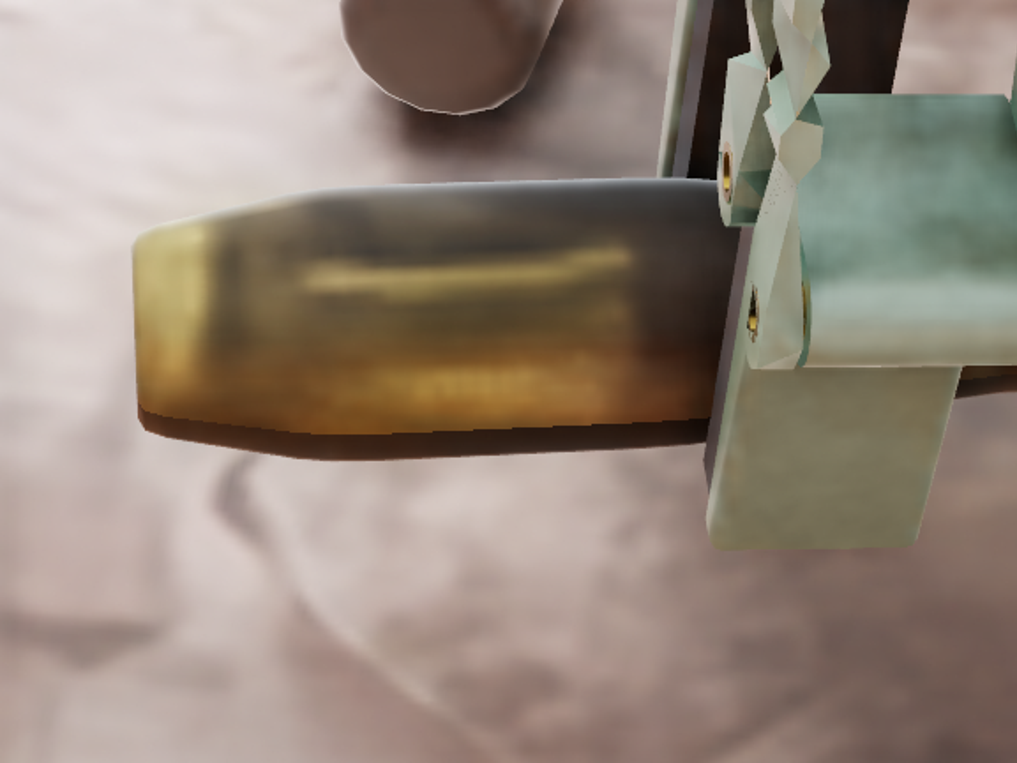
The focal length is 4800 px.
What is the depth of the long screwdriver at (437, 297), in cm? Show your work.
Actual size: about 2.9 cm
Endpoints: (434, 183), (442, 457)
Size in pixels = sqrt((442 - 434)^2 + (457 - 183)^2) = 274 px
Distance = focal length * actual size / size in pixels = 4800 * 2.9 / 274 = 50.8 cm
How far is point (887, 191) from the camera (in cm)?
46.3
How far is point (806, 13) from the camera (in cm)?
43.5
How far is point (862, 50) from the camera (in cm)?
51.9
